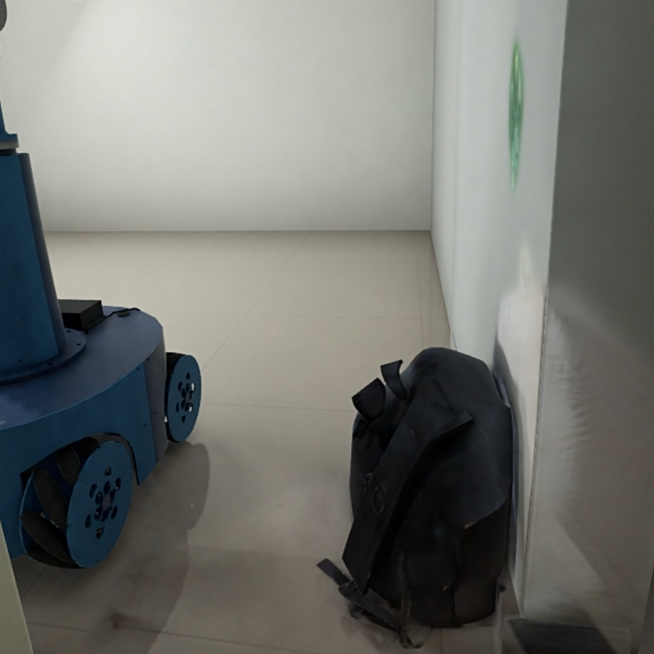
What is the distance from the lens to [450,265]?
1797 mm

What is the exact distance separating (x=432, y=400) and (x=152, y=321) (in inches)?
25.66

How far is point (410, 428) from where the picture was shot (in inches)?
32.28

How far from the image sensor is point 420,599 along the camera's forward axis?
2.645ft

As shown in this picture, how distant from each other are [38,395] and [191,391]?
1.250 ft

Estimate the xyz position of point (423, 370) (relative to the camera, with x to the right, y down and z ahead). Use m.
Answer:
(0.149, 0.063, 0.861)

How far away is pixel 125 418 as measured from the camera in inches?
37.11

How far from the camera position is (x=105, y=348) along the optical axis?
1.039 meters

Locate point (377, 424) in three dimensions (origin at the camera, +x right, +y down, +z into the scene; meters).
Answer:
(0.086, 0.161, 0.960)

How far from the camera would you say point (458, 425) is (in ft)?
2.523

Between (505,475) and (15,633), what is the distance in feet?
2.179

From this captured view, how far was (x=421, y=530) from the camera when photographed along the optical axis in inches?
31.53

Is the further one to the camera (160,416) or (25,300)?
(160,416)

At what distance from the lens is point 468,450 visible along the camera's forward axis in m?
0.784

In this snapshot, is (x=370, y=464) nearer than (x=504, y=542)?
No

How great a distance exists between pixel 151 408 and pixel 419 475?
0.509 meters

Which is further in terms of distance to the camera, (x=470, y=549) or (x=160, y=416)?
(x=160, y=416)
